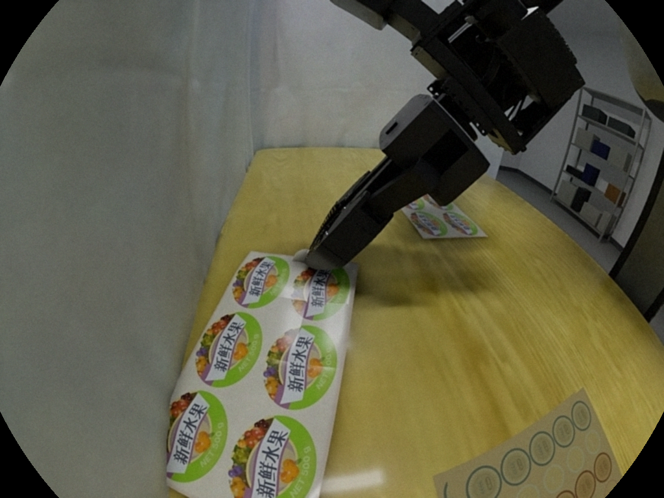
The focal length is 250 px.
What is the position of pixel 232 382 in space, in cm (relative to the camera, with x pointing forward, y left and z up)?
(14.5, 6.6, -8.9)

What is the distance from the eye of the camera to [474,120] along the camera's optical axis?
0.126 metres

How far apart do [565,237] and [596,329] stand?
0.243 meters

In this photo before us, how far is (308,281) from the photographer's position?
223mm

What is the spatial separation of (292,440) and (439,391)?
10.3cm

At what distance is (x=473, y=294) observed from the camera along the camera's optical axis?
8.85 inches

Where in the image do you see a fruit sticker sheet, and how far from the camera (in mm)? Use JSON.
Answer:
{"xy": [290, 331], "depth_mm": 183}

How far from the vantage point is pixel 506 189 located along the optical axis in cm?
50.3

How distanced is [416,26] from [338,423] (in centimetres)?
24.3

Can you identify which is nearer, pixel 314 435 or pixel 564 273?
pixel 314 435

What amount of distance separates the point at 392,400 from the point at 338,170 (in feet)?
1.389

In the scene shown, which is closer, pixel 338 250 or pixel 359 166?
pixel 338 250

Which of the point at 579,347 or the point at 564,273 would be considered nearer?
the point at 579,347

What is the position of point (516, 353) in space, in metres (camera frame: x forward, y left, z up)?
(0.166, -0.159, -0.090)

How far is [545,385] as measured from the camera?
137mm

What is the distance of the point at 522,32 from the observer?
0.277 feet

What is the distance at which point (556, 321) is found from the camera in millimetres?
190

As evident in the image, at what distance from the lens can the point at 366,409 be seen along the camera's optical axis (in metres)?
0.139
